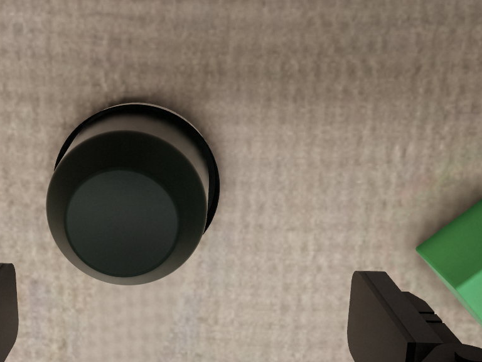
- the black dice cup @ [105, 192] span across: 68 millimetres
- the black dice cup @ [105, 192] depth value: 231 millimetres
